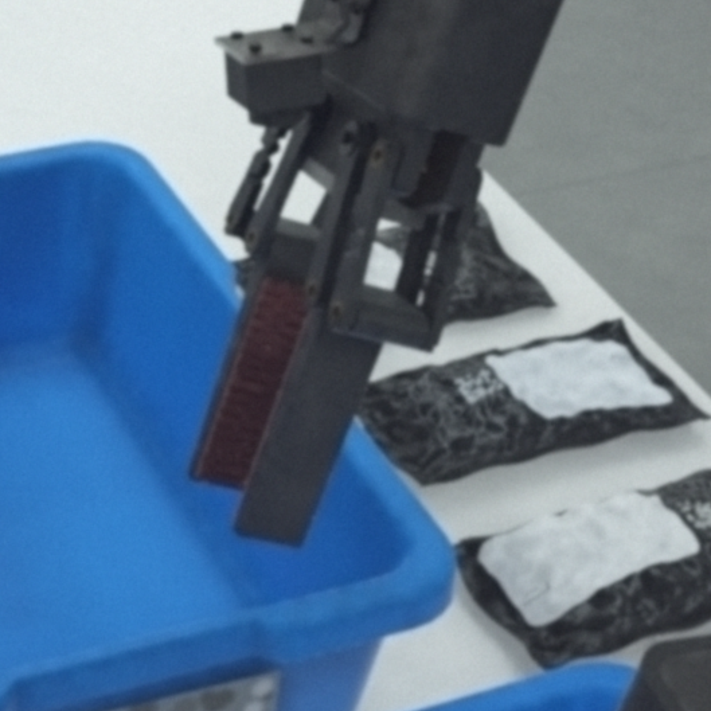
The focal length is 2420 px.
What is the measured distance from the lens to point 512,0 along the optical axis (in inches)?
26.83

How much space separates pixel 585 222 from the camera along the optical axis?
88.28 inches

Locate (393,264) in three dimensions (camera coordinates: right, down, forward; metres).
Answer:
(0.016, -0.040, 1.053)

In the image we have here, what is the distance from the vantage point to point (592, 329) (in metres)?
1.032

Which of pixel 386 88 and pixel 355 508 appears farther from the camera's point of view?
pixel 355 508

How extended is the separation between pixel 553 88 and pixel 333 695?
5.643 ft

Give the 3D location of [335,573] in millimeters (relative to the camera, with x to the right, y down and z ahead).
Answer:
(-7, 75, 831)

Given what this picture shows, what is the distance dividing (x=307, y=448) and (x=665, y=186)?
161.8 cm

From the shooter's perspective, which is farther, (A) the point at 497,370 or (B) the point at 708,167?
(B) the point at 708,167

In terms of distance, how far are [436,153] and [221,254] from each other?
0.228m

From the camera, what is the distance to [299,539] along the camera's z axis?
74.2cm

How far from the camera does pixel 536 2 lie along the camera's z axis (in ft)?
2.245

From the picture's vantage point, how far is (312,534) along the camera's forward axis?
845mm

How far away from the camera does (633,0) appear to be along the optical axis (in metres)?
2.645

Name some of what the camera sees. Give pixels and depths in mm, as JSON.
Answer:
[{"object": "black packet", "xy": [534, 390], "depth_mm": 972}]

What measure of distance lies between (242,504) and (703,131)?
173.3cm

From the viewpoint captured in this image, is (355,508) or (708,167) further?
(708,167)

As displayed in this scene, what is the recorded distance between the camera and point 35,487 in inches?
36.68
